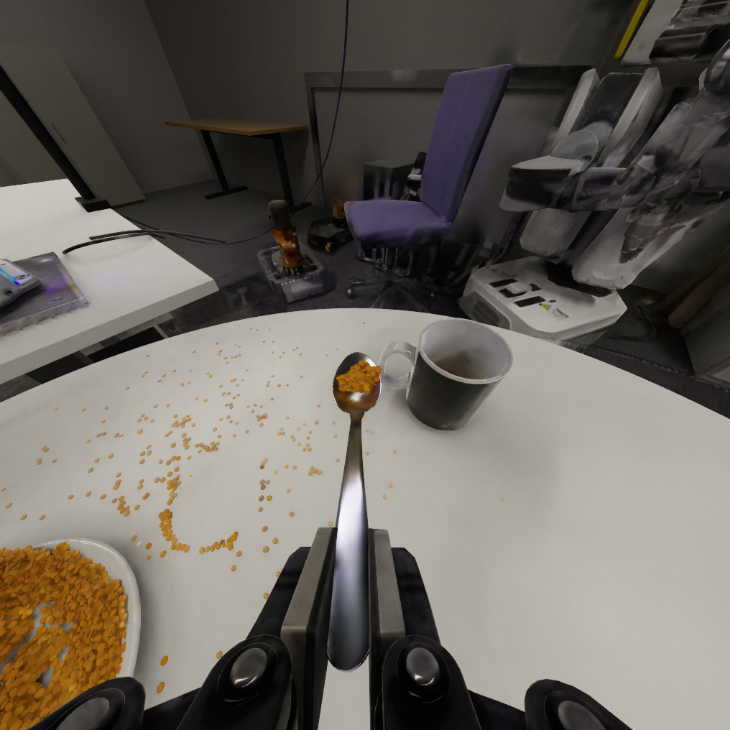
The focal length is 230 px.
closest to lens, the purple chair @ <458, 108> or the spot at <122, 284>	spot at <122, 284>
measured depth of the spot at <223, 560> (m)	0.197
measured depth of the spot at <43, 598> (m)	0.175
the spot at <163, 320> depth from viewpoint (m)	1.282
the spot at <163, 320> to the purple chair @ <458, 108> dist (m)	1.790
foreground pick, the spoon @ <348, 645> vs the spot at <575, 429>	spoon @ <348, 645>
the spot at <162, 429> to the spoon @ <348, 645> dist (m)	0.322
